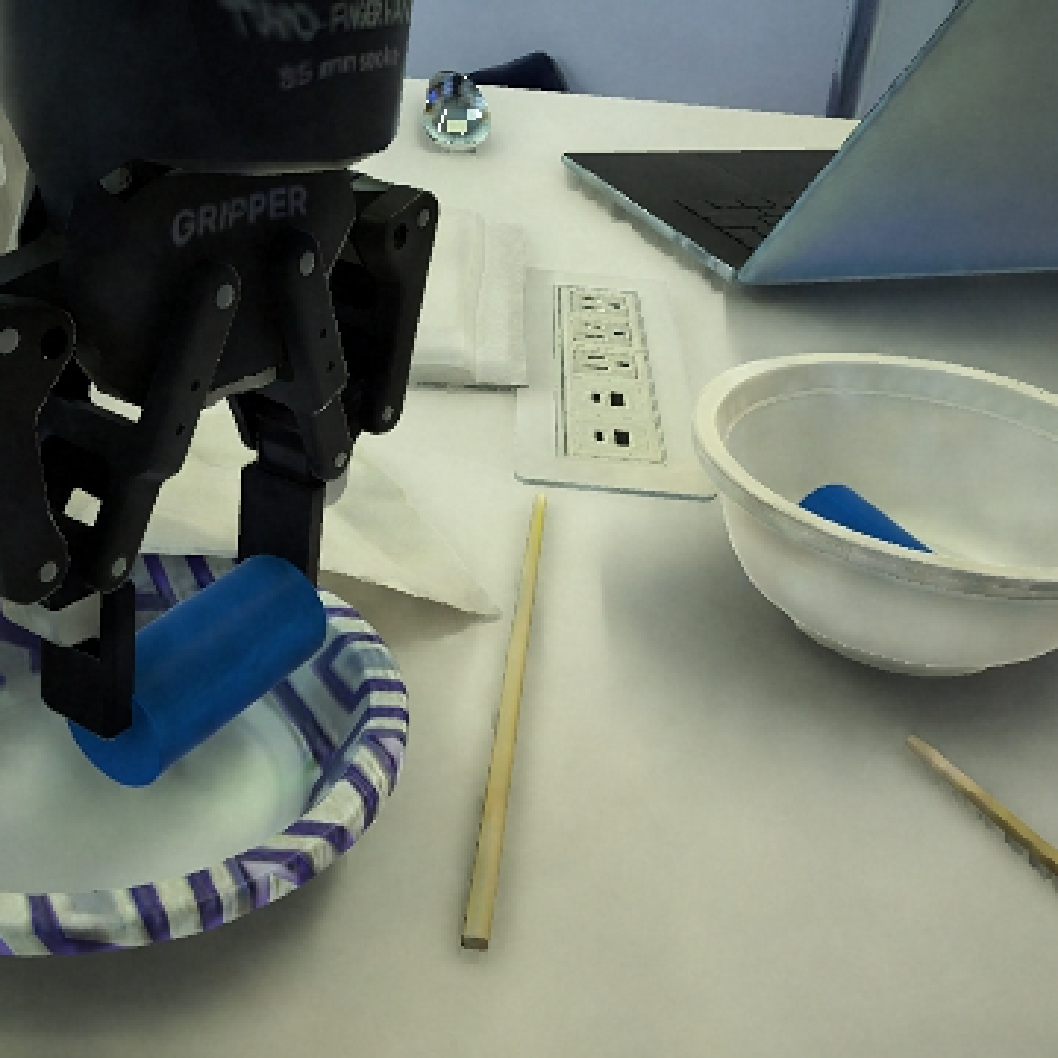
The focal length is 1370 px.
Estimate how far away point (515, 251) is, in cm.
73.7
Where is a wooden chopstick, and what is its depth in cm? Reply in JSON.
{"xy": [506, 727], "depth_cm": 38.0}
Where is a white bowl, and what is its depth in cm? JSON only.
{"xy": [894, 430], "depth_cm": 49.5}
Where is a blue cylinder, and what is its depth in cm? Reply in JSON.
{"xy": [207, 677], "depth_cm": 30.2}
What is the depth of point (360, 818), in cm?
29.7
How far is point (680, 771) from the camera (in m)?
0.377
